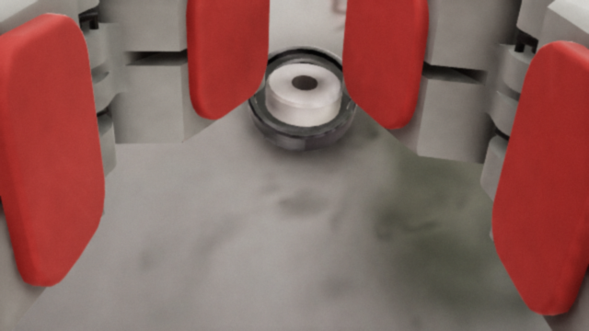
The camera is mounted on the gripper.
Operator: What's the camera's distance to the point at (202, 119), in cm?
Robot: The camera depth at the point at (202, 119) is 11.5 cm.
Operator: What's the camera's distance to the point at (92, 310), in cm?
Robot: The camera depth at the point at (92, 310) is 15.0 cm.
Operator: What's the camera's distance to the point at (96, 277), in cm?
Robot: The camera depth at the point at (96, 277) is 15.4 cm.
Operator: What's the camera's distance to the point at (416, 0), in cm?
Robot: The camera depth at the point at (416, 0) is 10.0 cm.
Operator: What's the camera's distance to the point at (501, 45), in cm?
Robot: The camera depth at the point at (501, 45) is 9.7 cm.
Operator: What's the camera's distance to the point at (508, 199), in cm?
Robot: The camera depth at the point at (508, 199) is 7.6 cm.
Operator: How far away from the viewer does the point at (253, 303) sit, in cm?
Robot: The camera is separated from the point at (253, 303) by 15.2 cm.
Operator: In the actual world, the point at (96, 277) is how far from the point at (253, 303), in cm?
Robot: Measured point to point, the point at (96, 277) and the point at (253, 303) are 4.4 cm apart.
